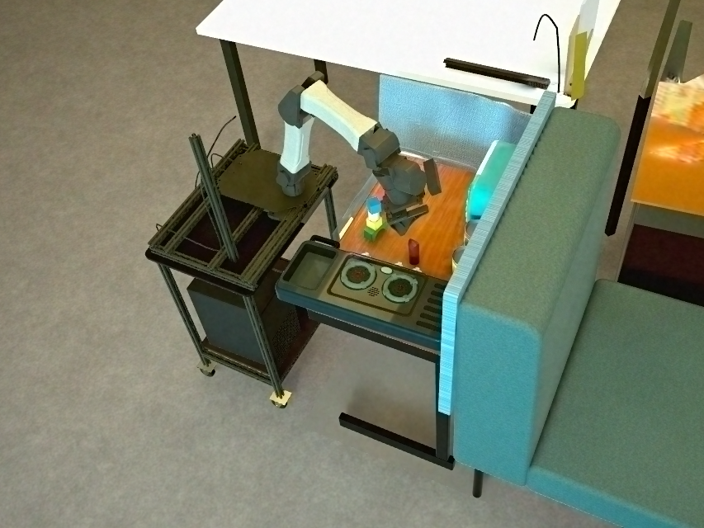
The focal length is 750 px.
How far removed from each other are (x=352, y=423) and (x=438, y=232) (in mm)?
732

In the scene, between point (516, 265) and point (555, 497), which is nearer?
point (516, 265)

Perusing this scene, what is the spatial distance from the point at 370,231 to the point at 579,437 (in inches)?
29.03

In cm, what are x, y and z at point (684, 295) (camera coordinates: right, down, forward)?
(98.0, 9.4, 220.5)

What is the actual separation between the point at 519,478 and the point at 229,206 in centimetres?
107.9

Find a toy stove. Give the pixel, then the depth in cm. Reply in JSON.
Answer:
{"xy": [311, 281], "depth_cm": 189.0}

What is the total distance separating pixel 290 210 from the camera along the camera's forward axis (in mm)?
2057

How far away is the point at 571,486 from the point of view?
1.789 m

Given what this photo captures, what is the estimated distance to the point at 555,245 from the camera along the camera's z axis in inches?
59.87

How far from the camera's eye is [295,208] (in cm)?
206.3

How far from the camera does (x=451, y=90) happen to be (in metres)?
2.172

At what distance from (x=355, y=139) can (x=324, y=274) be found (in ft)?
1.223

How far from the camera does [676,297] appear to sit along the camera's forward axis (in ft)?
7.295

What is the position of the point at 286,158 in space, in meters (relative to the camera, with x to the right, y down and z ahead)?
(-0.170, -0.274, 1.943)

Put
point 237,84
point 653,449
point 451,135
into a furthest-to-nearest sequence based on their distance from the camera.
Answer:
point 237,84
point 451,135
point 653,449

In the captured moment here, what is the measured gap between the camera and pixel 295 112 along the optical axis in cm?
173.1

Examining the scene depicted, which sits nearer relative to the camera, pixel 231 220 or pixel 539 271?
pixel 539 271

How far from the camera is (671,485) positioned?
175.9 cm
